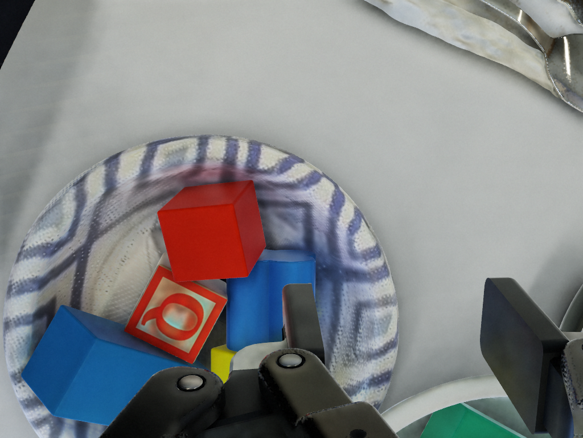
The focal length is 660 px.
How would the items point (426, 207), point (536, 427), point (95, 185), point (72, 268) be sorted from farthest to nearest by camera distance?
point (426, 207) → point (72, 268) → point (95, 185) → point (536, 427)

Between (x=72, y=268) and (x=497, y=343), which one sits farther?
(x=72, y=268)

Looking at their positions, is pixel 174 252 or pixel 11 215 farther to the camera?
pixel 11 215

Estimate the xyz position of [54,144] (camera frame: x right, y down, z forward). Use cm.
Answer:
(-9.9, -3.1, 27.3)

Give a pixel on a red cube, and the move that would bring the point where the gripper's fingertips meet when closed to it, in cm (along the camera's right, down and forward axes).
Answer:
(209, 243), offset (-5.7, -1.5, 6.9)

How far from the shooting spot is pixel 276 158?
0.805 ft

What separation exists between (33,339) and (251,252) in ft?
0.289

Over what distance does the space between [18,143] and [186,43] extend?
3.18 inches

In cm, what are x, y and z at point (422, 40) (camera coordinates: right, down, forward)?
(5.6, -7.7, 28.3)

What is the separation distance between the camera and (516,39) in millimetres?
280

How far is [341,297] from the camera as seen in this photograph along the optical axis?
277mm

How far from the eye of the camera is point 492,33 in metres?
0.275

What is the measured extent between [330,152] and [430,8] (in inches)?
2.82

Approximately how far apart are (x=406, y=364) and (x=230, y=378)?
0.613ft

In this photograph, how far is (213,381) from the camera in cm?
11.7

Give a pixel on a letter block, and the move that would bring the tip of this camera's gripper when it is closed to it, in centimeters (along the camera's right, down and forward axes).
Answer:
[171, 317], offset (-7.4, 1.4, 8.3)

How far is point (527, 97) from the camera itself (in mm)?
290

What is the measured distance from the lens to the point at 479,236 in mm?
296

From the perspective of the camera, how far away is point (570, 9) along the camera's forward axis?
0.278 meters
